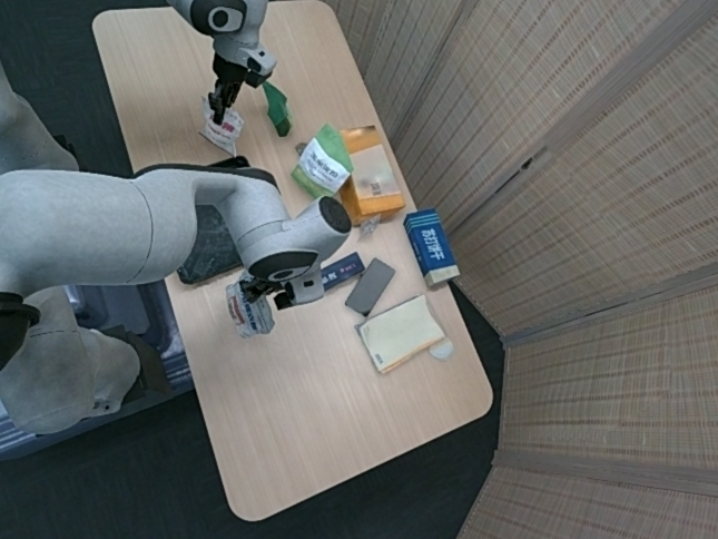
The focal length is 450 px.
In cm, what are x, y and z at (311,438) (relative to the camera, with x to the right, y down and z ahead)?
(-11.1, 39.8, 104.5)

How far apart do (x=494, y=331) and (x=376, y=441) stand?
114.6 centimetres

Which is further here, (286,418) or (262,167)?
(262,167)

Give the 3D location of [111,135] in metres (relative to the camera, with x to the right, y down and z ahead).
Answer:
(-1.029, -0.558, 1.921)

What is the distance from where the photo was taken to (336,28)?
4.790 feet

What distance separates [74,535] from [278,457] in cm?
96.1

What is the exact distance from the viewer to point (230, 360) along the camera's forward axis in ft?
3.480

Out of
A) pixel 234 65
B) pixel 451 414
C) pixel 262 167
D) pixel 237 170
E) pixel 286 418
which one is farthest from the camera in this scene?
pixel 262 167

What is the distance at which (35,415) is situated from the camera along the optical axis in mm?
611

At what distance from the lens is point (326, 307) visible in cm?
115.5

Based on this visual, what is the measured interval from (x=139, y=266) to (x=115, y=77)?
3.342ft

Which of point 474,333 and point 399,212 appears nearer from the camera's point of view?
point 399,212

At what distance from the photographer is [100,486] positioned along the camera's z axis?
152.0 centimetres

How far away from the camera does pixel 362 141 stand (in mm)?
1262

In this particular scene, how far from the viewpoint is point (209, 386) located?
40.61 inches

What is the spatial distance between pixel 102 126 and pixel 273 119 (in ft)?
3.458

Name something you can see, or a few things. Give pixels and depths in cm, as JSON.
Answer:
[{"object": "dark blue box", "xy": [332, 277], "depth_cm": 114.7}]

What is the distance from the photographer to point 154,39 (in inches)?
50.68
